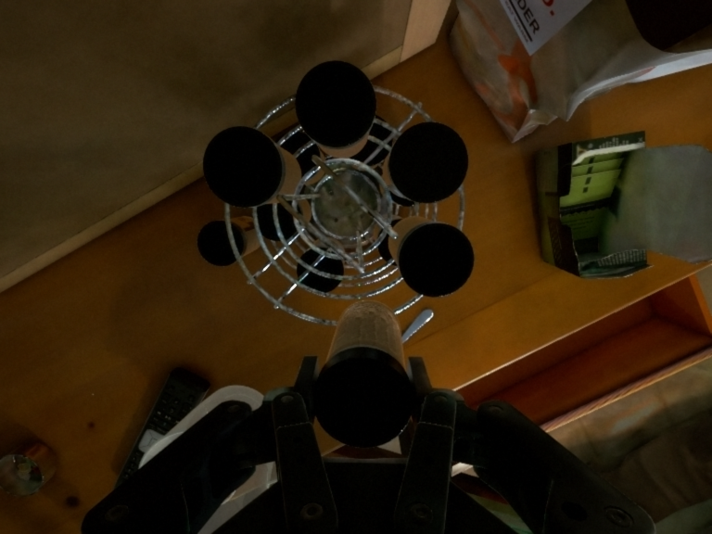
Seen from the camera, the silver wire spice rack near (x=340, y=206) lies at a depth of 0.440 m.
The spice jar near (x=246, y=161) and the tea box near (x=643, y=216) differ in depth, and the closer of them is the spice jar.
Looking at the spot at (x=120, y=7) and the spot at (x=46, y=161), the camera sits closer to the spot at (x=120, y=7).
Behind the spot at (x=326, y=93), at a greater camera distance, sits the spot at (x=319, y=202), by 0.232 m.
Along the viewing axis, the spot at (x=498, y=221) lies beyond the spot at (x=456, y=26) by 0.069 m.
